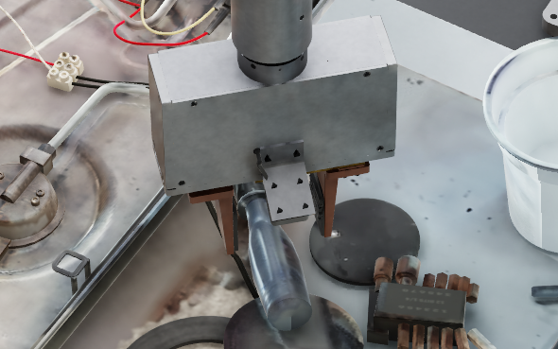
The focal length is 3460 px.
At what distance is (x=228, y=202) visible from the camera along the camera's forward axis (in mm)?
2135

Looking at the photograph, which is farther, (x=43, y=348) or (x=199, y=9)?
(x=199, y=9)

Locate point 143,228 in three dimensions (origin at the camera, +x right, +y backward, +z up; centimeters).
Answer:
(-8.7, -222.7, -3.5)

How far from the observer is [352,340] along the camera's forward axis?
2225mm

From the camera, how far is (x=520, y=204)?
2.260 meters

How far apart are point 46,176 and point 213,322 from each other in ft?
0.529

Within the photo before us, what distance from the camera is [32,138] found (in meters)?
2.330

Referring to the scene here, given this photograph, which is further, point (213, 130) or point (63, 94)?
point (63, 94)

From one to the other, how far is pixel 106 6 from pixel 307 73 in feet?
1.157

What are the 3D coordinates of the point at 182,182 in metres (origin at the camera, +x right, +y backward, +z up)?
(-0.059, -2.099, -0.005)

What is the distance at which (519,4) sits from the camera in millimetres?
3119

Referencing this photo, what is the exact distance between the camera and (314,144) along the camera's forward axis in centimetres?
210.0

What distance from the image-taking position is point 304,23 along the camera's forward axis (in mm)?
2025

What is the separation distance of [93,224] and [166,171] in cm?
20.1

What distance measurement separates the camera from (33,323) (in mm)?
2221

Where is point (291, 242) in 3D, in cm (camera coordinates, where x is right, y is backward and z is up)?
(0.8, -225.4, -4.4)

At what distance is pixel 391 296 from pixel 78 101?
27.0 centimetres

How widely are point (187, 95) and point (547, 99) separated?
12.99 inches

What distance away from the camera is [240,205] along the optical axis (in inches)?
89.98

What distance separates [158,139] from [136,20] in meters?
0.309
